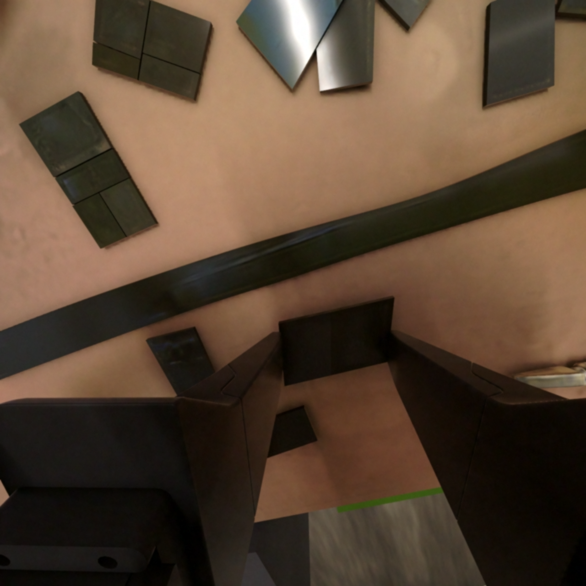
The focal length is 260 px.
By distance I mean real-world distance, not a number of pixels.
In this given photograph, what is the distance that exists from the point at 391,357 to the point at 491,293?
0.067 metres

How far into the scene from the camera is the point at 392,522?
1.332 meters

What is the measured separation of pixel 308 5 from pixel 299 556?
0.406 m

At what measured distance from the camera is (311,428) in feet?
0.492

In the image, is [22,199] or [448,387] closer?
[448,387]

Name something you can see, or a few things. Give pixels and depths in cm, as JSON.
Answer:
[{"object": "long dark strip", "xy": [18, 346], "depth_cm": 13.7}, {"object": "black rectangular tile", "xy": [301, 364], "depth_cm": 10.8}]

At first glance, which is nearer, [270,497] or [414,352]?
[414,352]

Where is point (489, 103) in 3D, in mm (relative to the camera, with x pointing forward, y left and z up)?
(98, -73, 70)

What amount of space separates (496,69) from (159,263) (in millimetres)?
153

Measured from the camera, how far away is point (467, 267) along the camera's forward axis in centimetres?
12.1

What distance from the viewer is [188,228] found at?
11.8 cm

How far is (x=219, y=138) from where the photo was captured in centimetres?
10.6

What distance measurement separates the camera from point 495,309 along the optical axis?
0.127 meters

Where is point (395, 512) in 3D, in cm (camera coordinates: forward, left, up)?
(130.9, -50.8, -108.8)

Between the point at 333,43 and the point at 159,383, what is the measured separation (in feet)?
0.561

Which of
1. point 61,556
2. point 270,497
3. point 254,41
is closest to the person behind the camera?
point 61,556

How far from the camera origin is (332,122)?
0.339 feet

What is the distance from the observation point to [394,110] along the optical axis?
0.333ft
